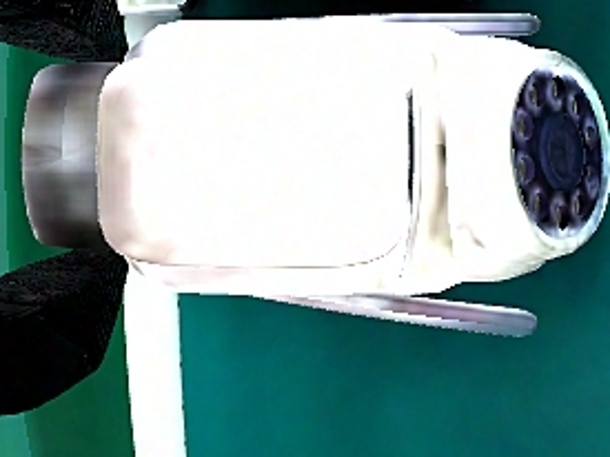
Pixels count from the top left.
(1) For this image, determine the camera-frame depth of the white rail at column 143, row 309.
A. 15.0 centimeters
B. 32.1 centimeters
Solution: B
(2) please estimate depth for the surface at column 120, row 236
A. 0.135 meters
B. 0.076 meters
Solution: A
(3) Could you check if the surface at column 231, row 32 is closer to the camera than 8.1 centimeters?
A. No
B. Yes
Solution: A
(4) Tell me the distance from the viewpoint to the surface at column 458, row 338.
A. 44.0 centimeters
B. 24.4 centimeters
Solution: B
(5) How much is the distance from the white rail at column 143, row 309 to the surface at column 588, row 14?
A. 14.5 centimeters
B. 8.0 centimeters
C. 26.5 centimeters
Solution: C
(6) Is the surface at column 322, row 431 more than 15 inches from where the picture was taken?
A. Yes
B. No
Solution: B
